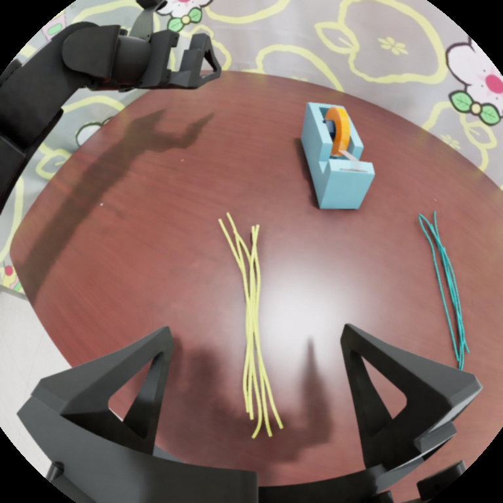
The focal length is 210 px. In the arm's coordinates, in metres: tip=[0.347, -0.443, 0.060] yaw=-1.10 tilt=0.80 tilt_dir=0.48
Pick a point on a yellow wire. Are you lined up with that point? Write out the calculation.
Yellow wire: at (240, 254)
Going straight down, the gripper lands at: (257, 338)
Error right in the picture ≈ -0.012 m
Error up in the picture ≈ 0.068 m
Picture right, in the arm's axes = (cos(yaw), sin(yaw)) = (cos(-1.10), sin(-1.10)) = (0.454, -0.891)
Picture up, in the arm's axes = (-sin(yaw), cos(yaw)) = (0.891, 0.454)
Move = error right × picture right + error up × picture up = -0.012 × (0.454, -0.891) + 0.068 × (0.891, 0.454) = (0.055, 0.042) m
New position = tip + move = (0.347, -0.443) + (0.055, 0.042) = (0.402, -0.401) m
Length of the move = √(0.055² + 0.042²) = 0.069 m
Lined up (within 0.02 m)? 0.069 ≥ 0.02, so no
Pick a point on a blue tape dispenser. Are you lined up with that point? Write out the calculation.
Blue tape dispenser: at (353, 175)
Going straight down, the gripper lands at: (257, 338)
Error right in the picture ≈ 0.085 m
Error up in the picture ≈ 0.122 m
Picture right, in the arm's axes = (cos(yaw), sin(yaw)) = (cos(-1.10), sin(-1.10)) = (0.454, -0.891)
Picture up, in the arm's axes = (-sin(yaw), cos(yaw)) = (0.891, 0.454)
Move = error right × picture right + error up × picture up = 0.085 × (0.454, -0.891) + 0.122 × (0.891, 0.454) = (0.147, -0.020) m
New position = tip + move = (0.347, -0.443) + (0.147, -0.020) = (0.494, -0.463) m
Length of the move = √(0.147² + (-0.020)²) = 0.148 m
Lined up (within 0.02 m)? 0.148 ≥ 0.02, so no
